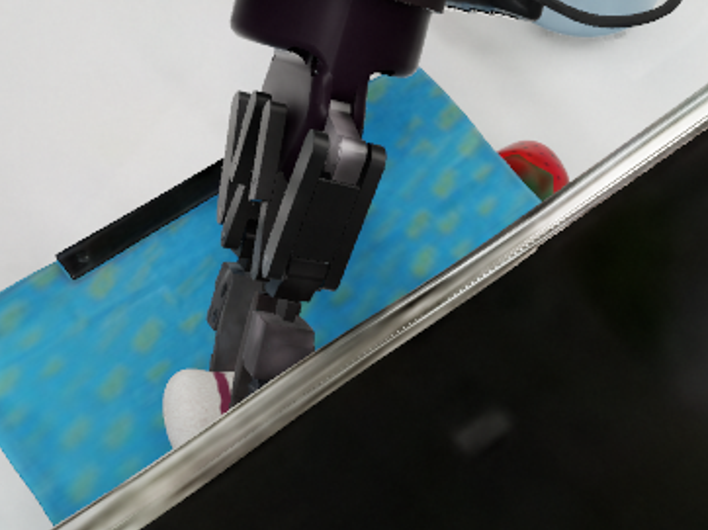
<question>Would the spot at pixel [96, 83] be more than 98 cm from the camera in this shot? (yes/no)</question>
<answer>no</answer>
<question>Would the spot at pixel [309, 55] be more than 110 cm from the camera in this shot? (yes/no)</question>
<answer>no</answer>
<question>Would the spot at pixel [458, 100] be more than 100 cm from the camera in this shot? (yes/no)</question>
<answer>no</answer>
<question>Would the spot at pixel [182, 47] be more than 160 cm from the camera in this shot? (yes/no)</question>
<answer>no</answer>
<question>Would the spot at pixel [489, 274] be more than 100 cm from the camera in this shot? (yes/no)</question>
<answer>no</answer>
